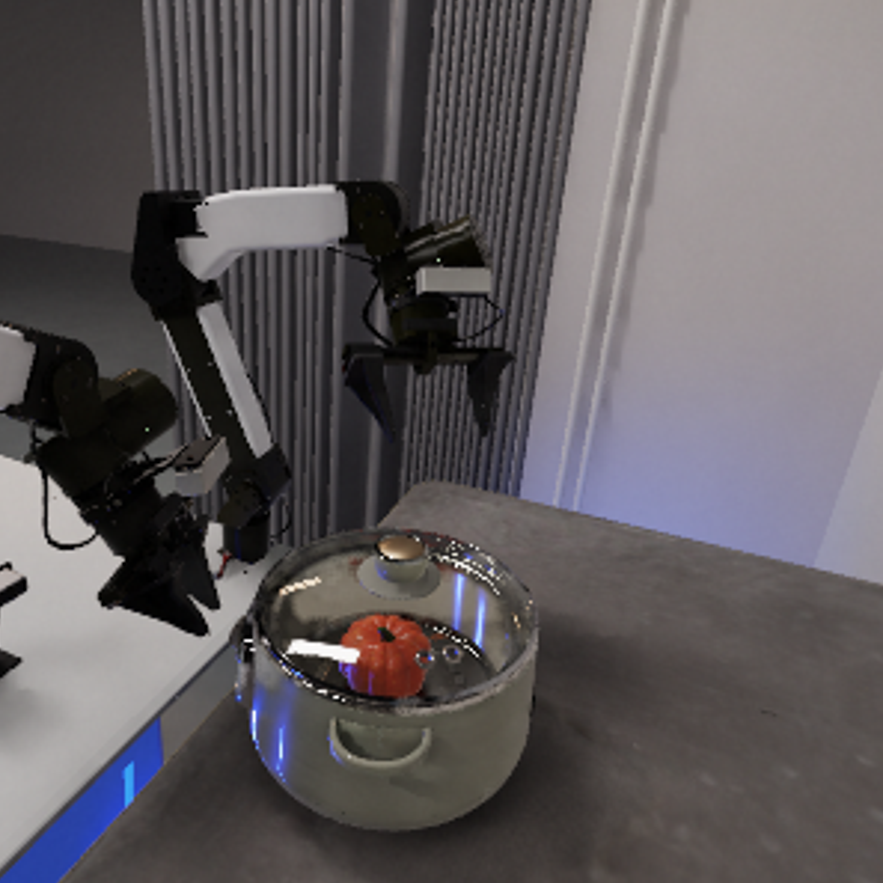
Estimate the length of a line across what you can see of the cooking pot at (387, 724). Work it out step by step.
Actual size ≈ 23.6 cm
Edges: (237, 703), (526, 745)
Size in pixels = sqrt((526 - 237)^2 + (745 - 703)^2) = 292 px
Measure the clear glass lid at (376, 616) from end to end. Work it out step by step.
Actual size ≈ 22.8 cm
Edges: (256, 616), (537, 616)
Size in pixels = 537 - 256 = 281 px
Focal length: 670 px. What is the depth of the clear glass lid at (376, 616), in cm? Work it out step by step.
Depth = focal length * actual size / size in pixels = 670 * 22.8 / 281 = 54.4 cm
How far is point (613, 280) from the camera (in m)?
1.539
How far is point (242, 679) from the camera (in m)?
0.538
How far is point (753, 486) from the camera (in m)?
1.577
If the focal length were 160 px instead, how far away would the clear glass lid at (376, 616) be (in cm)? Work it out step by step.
Depth = focal length * actual size / size in pixels = 160 * 22.8 / 281 = 13.0 cm
